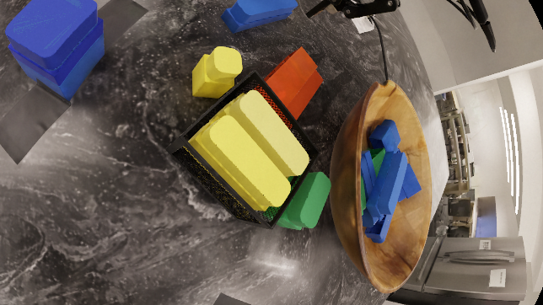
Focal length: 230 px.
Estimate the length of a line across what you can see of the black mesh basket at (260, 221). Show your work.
True size ≈ 11.3 cm
Edge pixels: (211, 196), (294, 118)
Size in the image = √((294 − 211)² + (196 − 118)²) = 114 px
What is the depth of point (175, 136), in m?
0.218
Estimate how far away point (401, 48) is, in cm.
68.4
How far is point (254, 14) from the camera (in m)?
0.242
